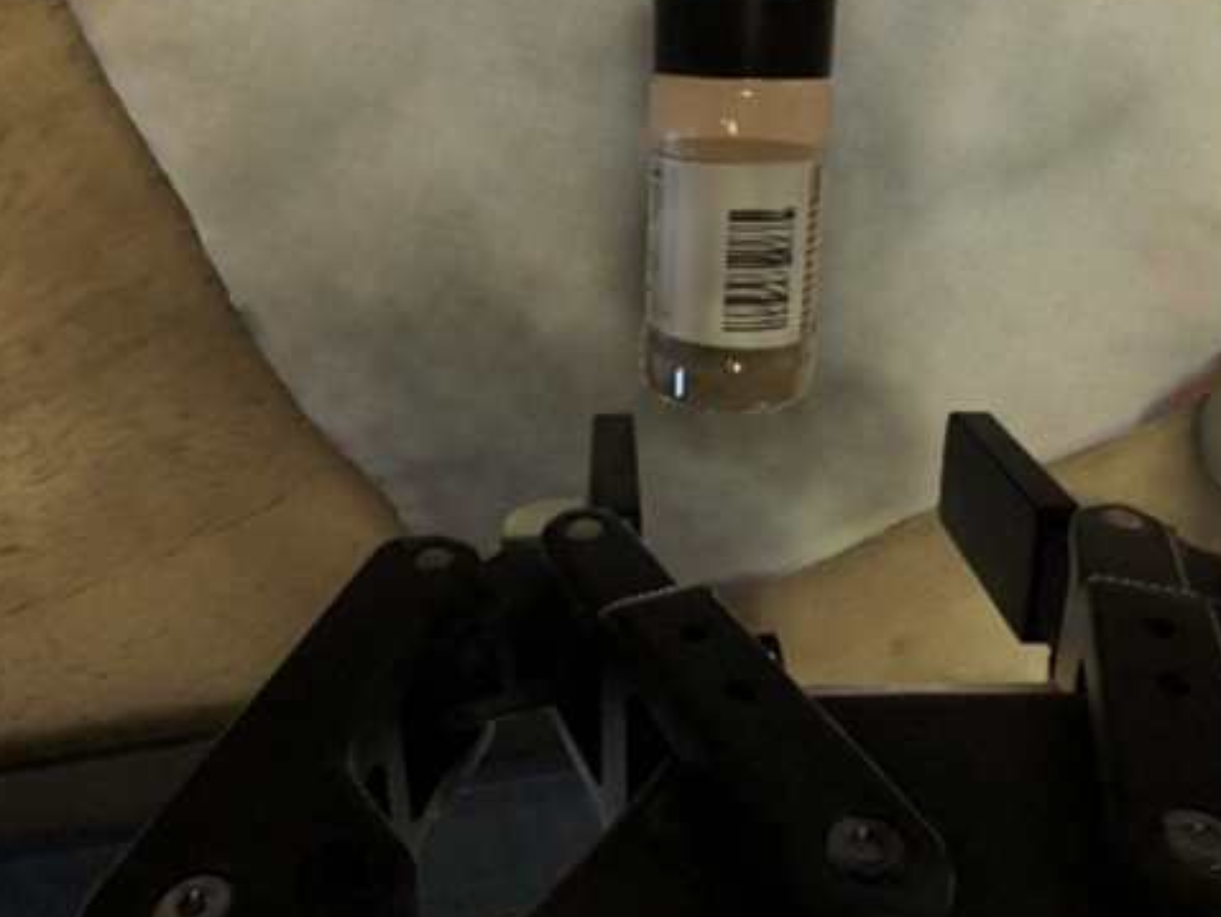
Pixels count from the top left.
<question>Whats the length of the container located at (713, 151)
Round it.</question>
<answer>It measures roughly 8 cm.</answer>
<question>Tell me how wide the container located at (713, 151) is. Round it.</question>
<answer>Probably around 4 cm.</answer>
